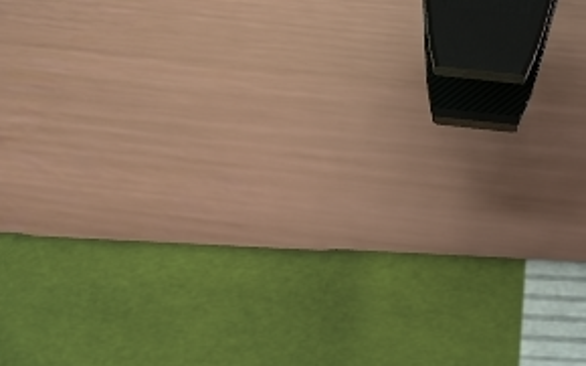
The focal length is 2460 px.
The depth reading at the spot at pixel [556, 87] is 64.0 cm.
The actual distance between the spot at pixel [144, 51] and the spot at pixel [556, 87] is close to 11.0 cm.
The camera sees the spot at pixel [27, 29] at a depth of 66.9 cm.
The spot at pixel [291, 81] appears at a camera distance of 64.6 cm.
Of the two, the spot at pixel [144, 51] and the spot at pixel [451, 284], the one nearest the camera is the spot at pixel [451, 284].
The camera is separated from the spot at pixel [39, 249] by 58.4 cm.
